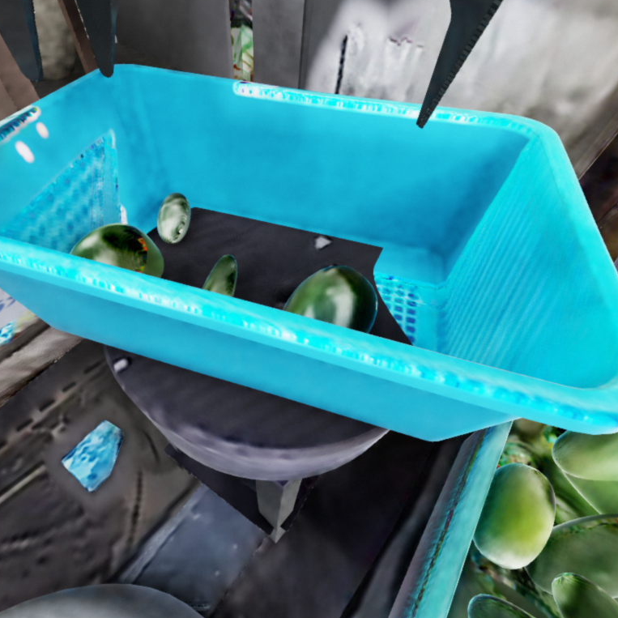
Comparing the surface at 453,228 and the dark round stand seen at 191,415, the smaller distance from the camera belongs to the dark round stand seen at 191,415.
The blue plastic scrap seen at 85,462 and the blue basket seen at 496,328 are 71.8 cm apart.
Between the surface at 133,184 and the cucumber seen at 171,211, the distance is 6.1 cm.
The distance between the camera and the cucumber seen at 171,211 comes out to 29.4 cm.
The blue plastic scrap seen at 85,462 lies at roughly 53.0 cm from the camera.
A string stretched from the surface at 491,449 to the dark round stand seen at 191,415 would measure 19.5 cm.
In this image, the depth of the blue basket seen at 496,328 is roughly 20.4 cm.
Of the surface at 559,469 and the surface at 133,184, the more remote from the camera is the surface at 133,184.
